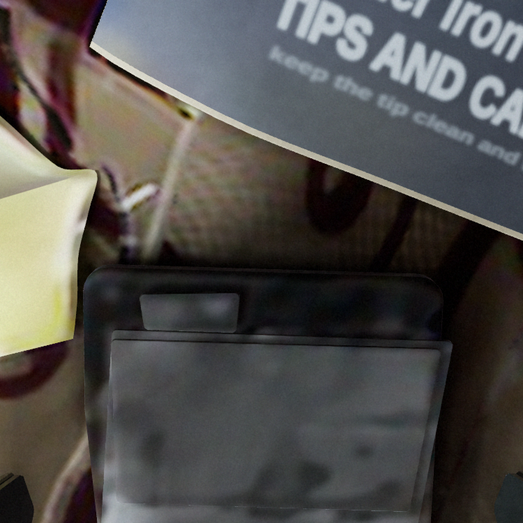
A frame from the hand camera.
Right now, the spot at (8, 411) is 0.059 m from the gripper tips.
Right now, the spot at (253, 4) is 0.083 m from the gripper tips.
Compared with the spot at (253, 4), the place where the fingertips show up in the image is lower.
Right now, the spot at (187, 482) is 0.026 m from the gripper tips.
